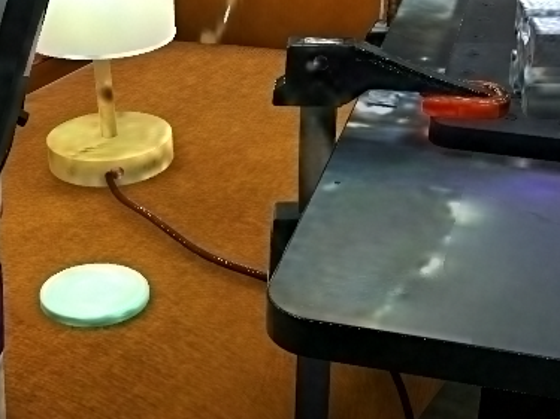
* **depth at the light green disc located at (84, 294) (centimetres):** 103.1
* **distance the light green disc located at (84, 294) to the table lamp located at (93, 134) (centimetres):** 26.6
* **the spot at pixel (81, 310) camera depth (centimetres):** 101.1
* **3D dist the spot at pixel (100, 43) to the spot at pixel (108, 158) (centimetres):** 11.7
